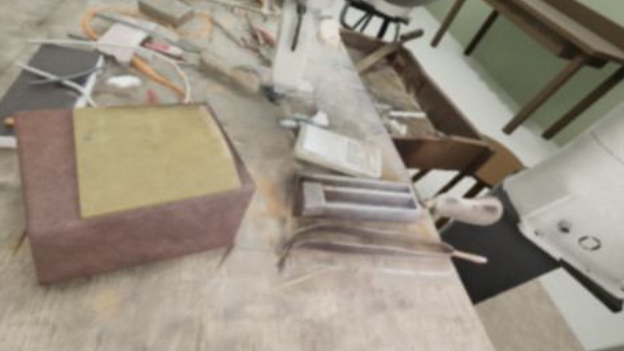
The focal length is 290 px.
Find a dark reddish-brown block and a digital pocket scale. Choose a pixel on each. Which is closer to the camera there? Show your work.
Dark reddish-brown block: at (55, 209), depth ≈ 18.6 cm
Digital pocket scale: at (364, 167), depth ≈ 39.8 cm
Depths: 18.6 < 39.8
Closer: dark reddish-brown block
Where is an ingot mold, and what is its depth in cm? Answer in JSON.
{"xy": [366, 201], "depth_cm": 37.0}
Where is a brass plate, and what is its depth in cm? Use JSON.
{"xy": [166, 141], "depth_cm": 24.4}
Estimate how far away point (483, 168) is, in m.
1.023
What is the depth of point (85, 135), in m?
0.224
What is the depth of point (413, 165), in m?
0.680
